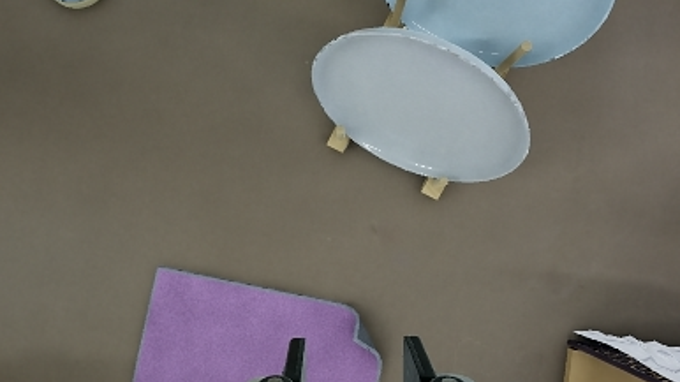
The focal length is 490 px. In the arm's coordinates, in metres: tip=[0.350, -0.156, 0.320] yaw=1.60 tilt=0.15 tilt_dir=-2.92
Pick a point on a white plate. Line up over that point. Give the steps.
White plate: pixel (390, 76)
Where the gripper would land: (348, 268)
Error right in the image ~ 0.033 m
Error up in the image ~ 0.166 m
Image right, in the arm's axes = (cos(yaw), sin(yaw)) = (cos(1.60), sin(1.60)) = (-0.029, 1.000)
Image up, in the arm's axes = (-sin(yaw), cos(yaw)) = (-1.000, -0.029)
Move = error right * image right + error up * image up = 0.033 * (-0.029, 1.000) + 0.166 * (-1.000, -0.029) = (-0.167, 0.028) m
Goal = tip + move = (0.350, -0.156) + (-0.167, 0.028) = (0.183, -0.128) m
Distance to move = sqrt((-0.167)**2 + 0.028**2) = 0.169 m
Lined up already (within 0.02 m)? 0.169 >= 0.02, so no
